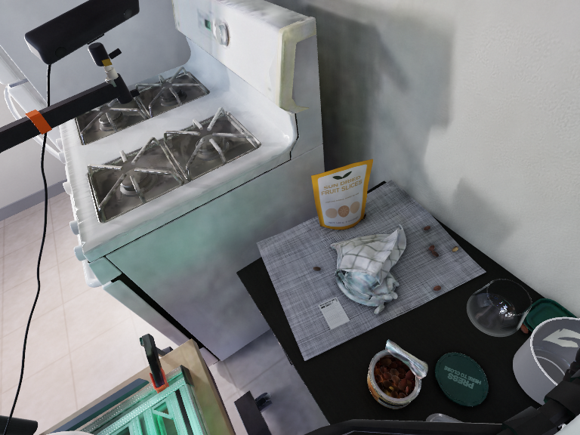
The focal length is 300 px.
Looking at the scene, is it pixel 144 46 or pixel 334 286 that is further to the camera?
pixel 144 46

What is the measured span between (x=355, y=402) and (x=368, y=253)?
28.9 centimetres

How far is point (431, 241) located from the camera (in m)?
0.746

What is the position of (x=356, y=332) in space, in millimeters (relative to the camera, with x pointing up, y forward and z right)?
(-240, 632, 139)

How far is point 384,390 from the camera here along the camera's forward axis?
52.4 centimetres

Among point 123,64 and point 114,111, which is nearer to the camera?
point 114,111

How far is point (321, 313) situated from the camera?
2.193ft

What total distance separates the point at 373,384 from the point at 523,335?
32.3 centimetres

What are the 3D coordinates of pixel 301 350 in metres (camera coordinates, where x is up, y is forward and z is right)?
(-0.274, 0.624, 0.024)

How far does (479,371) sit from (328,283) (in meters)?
0.326

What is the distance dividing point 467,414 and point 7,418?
2.701 feet

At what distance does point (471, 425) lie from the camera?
104mm

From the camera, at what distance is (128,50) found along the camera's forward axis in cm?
113.6

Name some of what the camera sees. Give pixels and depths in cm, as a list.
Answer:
- clear stemless glass [504,319]: 52.5 cm
- grey woven placemat [291,275]: 73.8 cm
- green lid [467,376]: 55.2 cm

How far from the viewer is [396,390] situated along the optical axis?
0.526 metres

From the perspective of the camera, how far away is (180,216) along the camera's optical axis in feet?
2.374

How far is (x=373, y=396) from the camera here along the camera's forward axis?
55.2 cm
